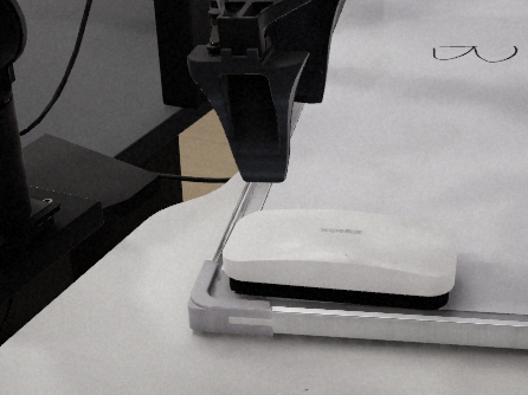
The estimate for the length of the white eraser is 12.9 cm.
